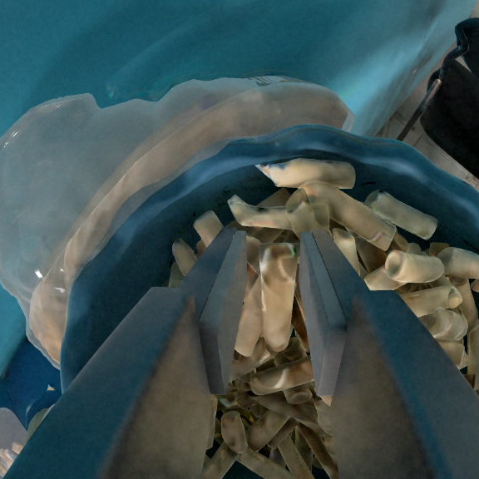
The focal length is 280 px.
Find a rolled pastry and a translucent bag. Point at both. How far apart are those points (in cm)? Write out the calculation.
Rolled pastry: at (274, 254), depth ≈ 8.7 cm
Translucent bag: at (122, 159), depth ≈ 10.1 cm
Offset across the image ≈ 7.3 cm
Depth offset = 10.1 − 8.7 = 1.4 cm
Total distance = √(offset across the image² + depth offset²) = √(7.3² + 1.4²) = 7.4 cm
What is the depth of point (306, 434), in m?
0.135
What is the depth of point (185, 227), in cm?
14.2
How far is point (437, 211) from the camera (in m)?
0.128
